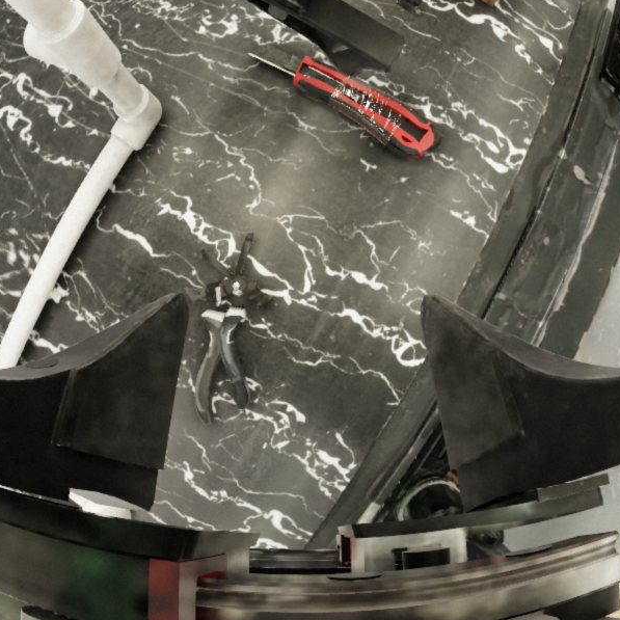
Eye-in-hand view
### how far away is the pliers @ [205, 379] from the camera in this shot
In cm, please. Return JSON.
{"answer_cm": 35.3}

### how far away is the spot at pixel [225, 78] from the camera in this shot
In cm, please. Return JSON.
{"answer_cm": 33.8}

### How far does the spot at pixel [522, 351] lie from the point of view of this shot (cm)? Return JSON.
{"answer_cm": 9.1}

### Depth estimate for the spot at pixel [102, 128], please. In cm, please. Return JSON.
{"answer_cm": 34.0}

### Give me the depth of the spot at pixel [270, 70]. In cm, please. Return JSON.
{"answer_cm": 33.8}

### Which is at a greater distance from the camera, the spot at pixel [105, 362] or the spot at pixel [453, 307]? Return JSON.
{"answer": "spot at pixel [453, 307]"}

